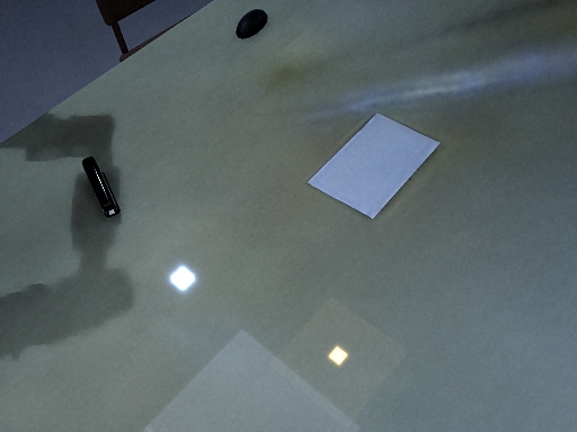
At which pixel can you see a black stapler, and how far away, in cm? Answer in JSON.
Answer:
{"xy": [89, 164], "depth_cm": 101.2}

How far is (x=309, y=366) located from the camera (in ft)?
2.62

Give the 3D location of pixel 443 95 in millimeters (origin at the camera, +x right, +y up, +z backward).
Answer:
(304, 238, -1097)

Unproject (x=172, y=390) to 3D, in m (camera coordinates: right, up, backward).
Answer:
(-0.164, -0.250, -0.797)

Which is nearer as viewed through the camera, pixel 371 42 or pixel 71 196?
pixel 71 196

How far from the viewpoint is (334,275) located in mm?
882

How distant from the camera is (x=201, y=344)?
2.739 ft

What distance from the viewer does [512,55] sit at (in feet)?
3.76

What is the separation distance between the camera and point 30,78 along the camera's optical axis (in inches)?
98.21

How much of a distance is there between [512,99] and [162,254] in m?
0.71

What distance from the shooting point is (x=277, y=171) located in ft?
3.35

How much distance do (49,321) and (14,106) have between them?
1.82m

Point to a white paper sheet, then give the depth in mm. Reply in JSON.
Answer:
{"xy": [392, 160], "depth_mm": 1008}

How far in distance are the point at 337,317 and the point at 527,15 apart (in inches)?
32.77

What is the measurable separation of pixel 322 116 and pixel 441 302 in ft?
1.46

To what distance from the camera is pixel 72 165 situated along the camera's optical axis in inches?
42.69

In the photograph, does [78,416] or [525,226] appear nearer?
[78,416]

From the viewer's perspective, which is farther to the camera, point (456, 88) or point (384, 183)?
point (456, 88)

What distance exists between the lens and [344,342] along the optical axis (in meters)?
0.81
